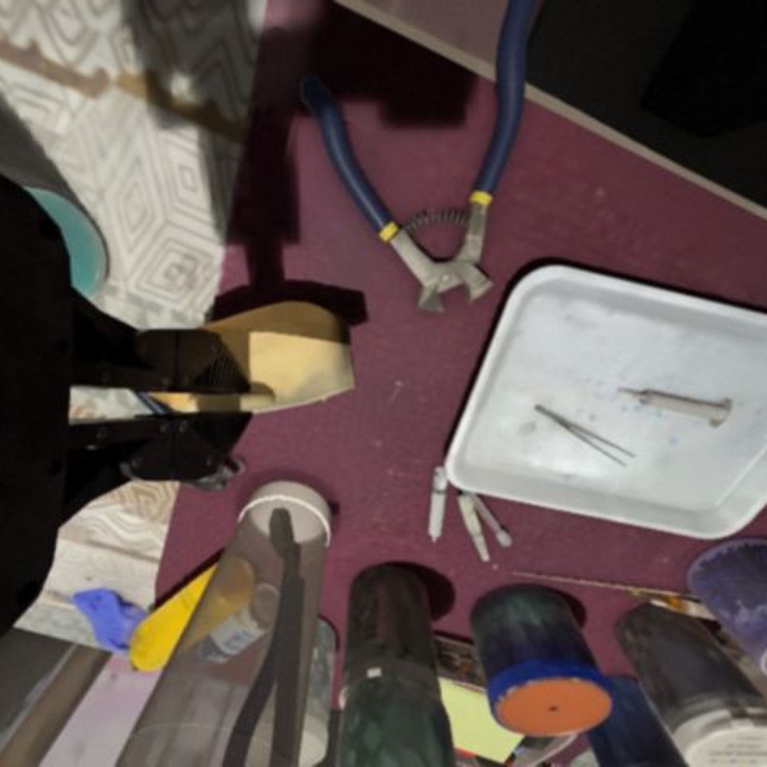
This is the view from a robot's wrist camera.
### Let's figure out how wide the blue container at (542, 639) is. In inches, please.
5 inches.

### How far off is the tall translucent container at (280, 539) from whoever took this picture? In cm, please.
28 centimeters.

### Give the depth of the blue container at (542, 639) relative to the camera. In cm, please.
35 centimeters.

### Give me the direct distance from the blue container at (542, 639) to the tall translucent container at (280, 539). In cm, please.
30 centimeters.

